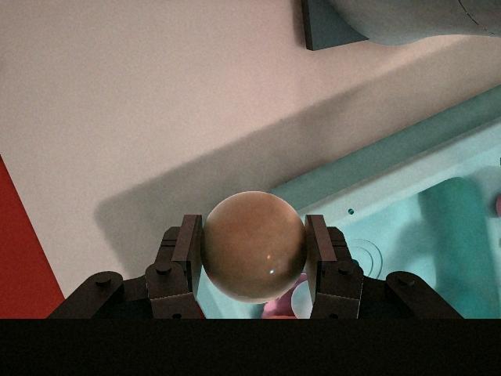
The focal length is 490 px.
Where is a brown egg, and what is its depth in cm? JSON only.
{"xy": [263, 261], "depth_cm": 17.3}
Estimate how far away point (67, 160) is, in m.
0.40
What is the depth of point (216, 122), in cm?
41.6
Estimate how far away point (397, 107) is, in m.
0.45
